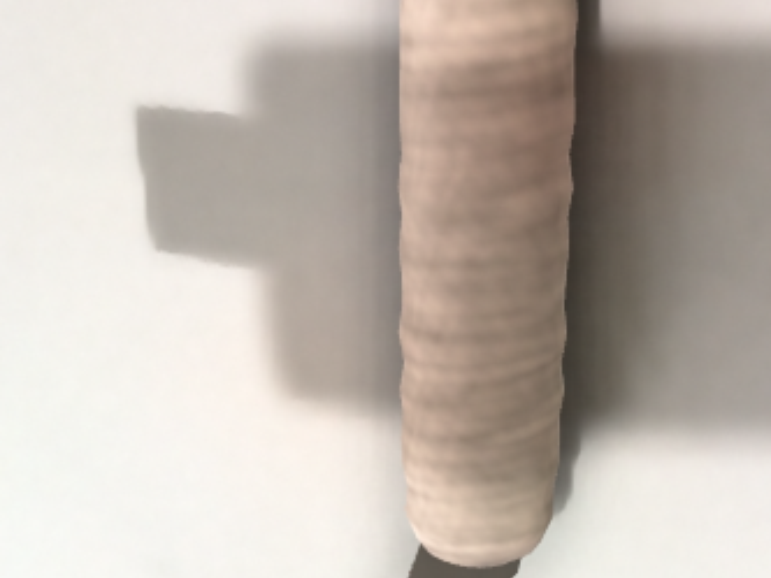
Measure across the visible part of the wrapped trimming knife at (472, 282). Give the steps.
True size ≈ 1.8 cm
Edges: (401, 281), (566, 284)
Size in the image = √((566 − 401)² + (284 − 281)²) = 165 px
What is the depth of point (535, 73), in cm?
10.4
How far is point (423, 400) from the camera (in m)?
0.121
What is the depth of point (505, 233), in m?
0.110
